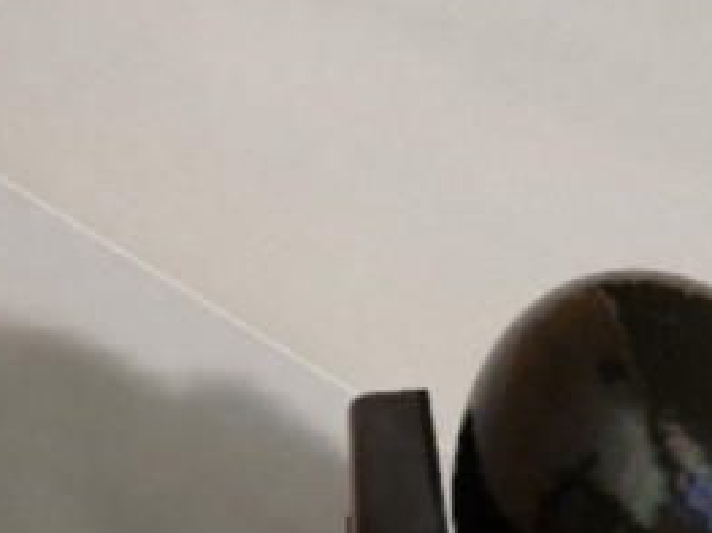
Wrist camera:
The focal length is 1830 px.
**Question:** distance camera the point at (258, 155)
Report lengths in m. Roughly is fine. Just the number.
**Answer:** 0.33

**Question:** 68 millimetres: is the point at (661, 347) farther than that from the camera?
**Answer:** Yes

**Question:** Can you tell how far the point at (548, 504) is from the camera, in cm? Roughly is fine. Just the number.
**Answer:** 14

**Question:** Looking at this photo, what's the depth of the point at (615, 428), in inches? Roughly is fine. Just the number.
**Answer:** 5

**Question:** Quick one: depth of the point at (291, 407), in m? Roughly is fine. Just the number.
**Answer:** 0.25

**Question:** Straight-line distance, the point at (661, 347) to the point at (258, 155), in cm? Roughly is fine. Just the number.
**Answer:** 20

